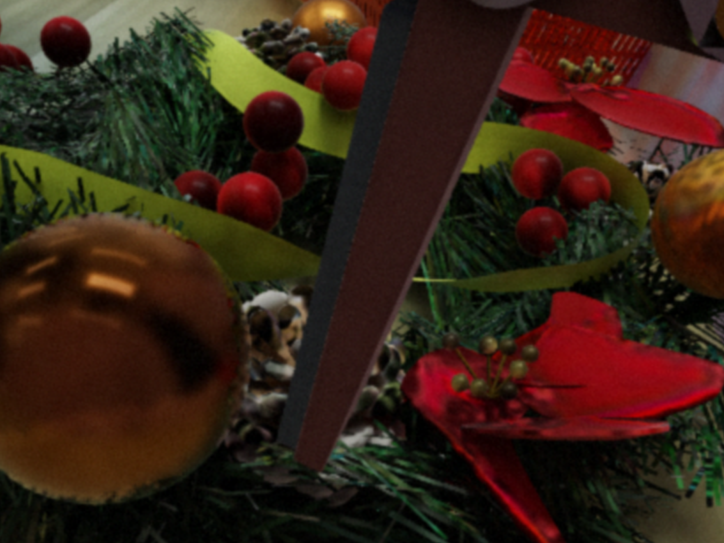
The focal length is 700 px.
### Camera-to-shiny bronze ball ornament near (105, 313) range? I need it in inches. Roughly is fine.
4 inches.

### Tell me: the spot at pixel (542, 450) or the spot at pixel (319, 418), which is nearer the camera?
The spot at pixel (319, 418).

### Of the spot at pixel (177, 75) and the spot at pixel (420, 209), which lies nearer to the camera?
The spot at pixel (420, 209).

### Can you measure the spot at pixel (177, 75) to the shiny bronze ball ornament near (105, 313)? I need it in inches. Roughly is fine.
7 inches.

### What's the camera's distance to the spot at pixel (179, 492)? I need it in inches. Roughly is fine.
5 inches.

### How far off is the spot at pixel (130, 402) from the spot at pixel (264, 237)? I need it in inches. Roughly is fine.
3 inches.

